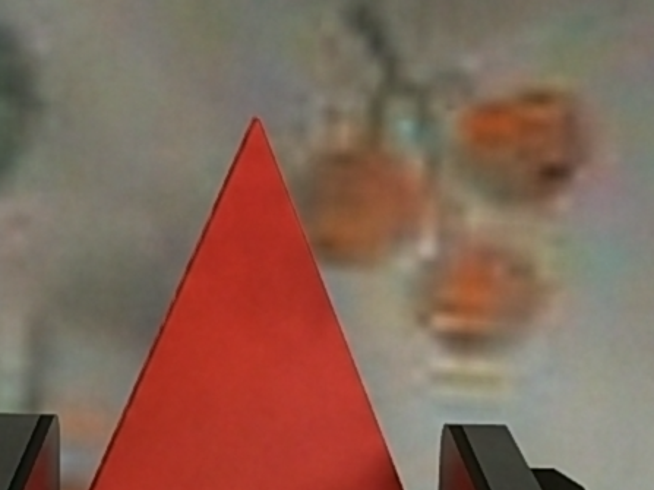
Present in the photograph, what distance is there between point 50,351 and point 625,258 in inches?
3.48

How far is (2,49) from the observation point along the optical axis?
0.650 ft

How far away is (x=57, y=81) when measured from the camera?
0.655 feet

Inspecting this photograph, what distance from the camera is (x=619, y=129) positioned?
206 mm

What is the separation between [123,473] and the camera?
0.156 m

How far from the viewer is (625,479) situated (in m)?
0.219

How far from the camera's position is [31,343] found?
8.21 inches

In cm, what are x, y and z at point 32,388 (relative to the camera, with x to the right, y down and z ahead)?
(-4.5, 2.2, 21.0)

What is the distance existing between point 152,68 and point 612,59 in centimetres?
6.8

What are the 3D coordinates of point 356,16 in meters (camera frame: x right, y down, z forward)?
(0.004, -0.034, 0.200)

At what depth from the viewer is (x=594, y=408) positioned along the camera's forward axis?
0.708 feet

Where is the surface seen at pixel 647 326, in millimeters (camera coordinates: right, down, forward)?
(48, 12, 213)

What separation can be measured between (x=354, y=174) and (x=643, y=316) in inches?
1.93

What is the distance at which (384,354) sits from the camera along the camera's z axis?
212 millimetres

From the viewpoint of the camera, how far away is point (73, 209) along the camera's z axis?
20.4cm
